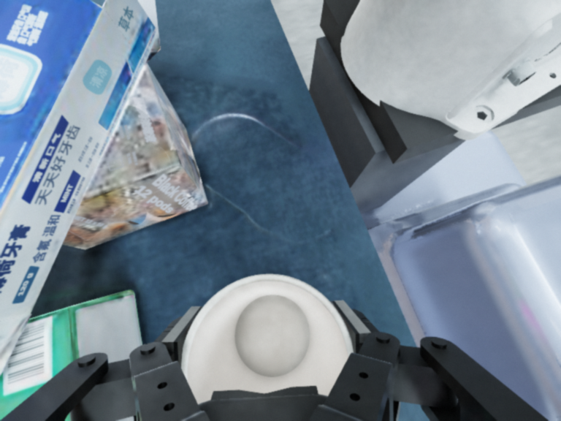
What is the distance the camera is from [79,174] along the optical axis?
142mm

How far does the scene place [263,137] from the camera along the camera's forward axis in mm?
239

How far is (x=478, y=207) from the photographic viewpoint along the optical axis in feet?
0.721

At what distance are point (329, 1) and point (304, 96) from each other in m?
0.093

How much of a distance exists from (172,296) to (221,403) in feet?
0.479

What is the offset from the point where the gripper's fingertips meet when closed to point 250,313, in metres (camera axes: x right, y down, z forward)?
(-0.014, 0.013, 0.040)

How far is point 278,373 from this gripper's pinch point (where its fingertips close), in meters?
0.057

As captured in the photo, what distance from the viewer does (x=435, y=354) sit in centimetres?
9.0

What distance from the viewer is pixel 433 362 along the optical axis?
0.088 meters

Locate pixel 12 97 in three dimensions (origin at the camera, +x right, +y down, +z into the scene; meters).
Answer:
(-0.122, -0.052, 0.120)

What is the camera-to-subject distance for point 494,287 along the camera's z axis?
0.684ft

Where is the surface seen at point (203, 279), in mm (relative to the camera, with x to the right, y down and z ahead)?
(-60, 54, 205)

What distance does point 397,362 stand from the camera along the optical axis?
0.089 metres

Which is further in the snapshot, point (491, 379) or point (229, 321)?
point (229, 321)

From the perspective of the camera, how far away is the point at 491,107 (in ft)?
0.705

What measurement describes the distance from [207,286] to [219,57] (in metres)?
0.221

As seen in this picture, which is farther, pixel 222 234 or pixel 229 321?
pixel 222 234

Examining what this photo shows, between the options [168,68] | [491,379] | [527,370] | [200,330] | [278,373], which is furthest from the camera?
[168,68]

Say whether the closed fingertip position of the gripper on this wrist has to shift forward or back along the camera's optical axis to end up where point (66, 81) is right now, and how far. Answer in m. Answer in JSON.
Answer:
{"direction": "back", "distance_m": 0.024}

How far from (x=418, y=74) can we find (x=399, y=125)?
3.8cm

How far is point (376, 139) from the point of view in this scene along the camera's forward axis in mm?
241

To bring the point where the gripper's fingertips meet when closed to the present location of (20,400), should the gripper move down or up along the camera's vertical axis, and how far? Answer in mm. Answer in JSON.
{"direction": "down", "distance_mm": 35}

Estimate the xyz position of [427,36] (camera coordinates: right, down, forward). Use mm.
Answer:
(95, -113, 170)

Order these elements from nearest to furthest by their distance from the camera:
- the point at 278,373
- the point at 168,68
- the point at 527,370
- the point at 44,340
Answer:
the point at 44,340 → the point at 278,373 → the point at 527,370 → the point at 168,68

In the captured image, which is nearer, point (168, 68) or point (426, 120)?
point (426, 120)

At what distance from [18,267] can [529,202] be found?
0.332 metres

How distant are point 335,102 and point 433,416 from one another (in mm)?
267
